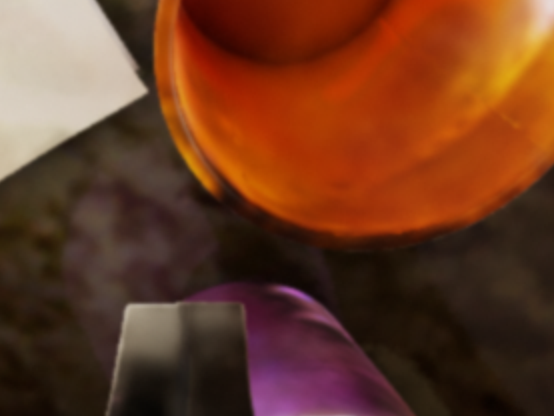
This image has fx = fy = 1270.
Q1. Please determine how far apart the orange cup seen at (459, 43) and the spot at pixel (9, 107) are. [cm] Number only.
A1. 10.1

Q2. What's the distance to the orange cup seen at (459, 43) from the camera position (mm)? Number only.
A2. 263

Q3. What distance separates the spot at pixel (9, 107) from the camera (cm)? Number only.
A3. 28.4

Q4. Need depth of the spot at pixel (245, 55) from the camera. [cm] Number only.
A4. 29.1

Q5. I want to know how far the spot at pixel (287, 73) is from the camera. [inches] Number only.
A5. 11.3

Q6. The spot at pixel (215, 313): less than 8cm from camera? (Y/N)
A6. N

